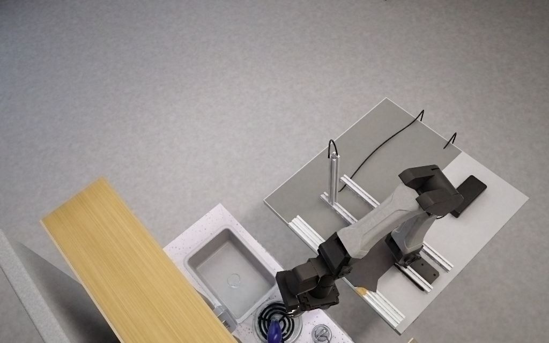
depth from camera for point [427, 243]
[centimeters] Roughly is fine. 130 cm
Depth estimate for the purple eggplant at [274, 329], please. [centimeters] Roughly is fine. 124 cm
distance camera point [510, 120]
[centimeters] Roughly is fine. 228 cm
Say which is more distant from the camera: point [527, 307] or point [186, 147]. point [186, 147]
